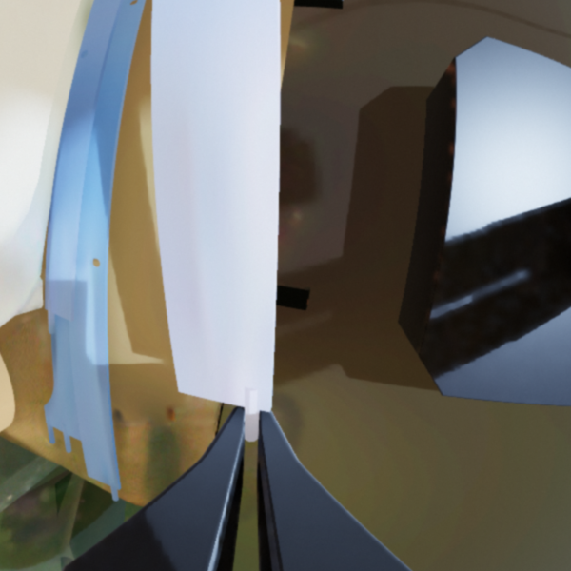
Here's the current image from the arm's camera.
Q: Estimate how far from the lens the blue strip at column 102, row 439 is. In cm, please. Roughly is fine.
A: Its depth is about 19cm.
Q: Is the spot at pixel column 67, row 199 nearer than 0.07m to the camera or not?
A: No.
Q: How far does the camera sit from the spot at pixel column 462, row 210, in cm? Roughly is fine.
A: Approximately 47cm.
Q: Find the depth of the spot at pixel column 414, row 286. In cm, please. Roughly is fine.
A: About 62cm.
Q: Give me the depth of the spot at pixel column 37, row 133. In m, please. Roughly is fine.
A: Looks like 0.13m.
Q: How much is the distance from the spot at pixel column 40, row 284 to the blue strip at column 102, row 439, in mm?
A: Somewhere around 110mm.
